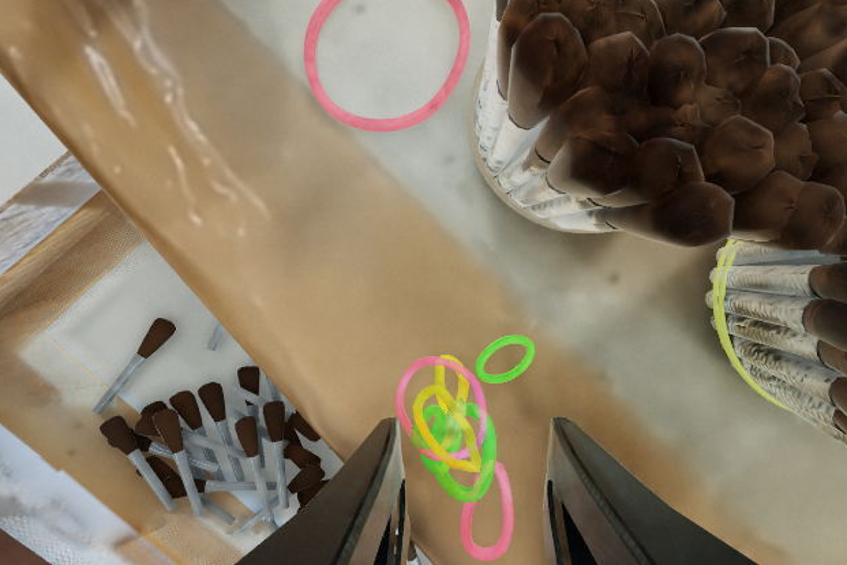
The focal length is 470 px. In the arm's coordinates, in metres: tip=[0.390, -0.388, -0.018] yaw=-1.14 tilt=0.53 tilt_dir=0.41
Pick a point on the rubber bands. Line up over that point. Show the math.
Rubber bands: pixel (456, 410)
Spot straight below the gripper: (470, 440)
Offset right in the picture ≈ -0.002 m
Offset up in the picture ≈ 0.007 m
Picture right, in the arm's axes = (cos(yaw), sin(yaw)) = (cos(-1.14), sin(-1.14)) = (0.418, -0.909)
Picture up, in the arm's axes = (-sin(yaw), cos(yaw)) = (0.909, 0.418)
Move = offset right × picture right + offset up × picture up = -0.002 × (0.418, -0.909) + 0.007 × (0.909, 0.418) = (0.006, 0.005) m
New position = tip + move = (0.390, -0.388) + (0.006, 0.005) = (0.396, -0.383) m
Length of the move = √(0.006² + 0.005²) = 0.008 m
Lined up before the move (within 0.02 m)? 0.008 < 0.02, so yes
